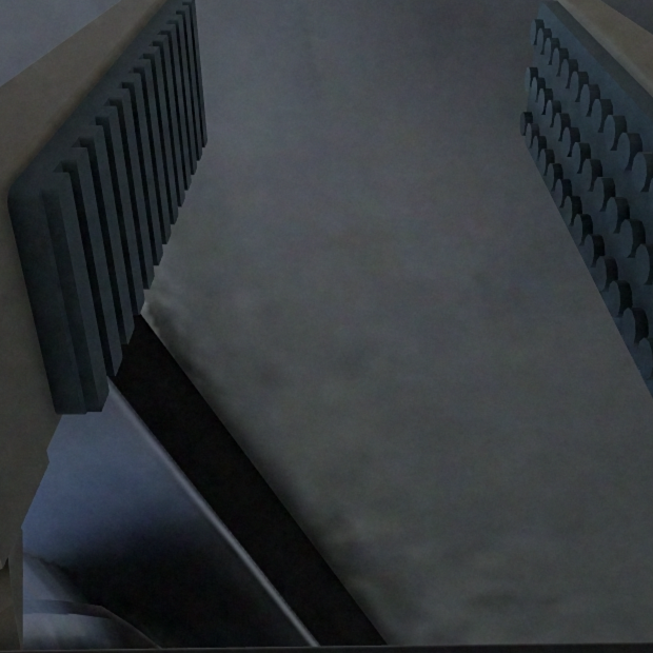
* **lateral and vertical end effector move to the spot at (x=136, y=482) (centimetres; count right and down as positive):** [-5.5, 11.6]
* **lateral and vertical end effector move to the spot at (x=197, y=619) (centimetres; count right and down as positive):** [-4.4, 16.3]
* **forward end effector travel left to the spot at (x=136, y=482) (centimetres):** 4.0
* **end effector advance needed to reach the spot at (x=197, y=619) (centimetres):** 3.6
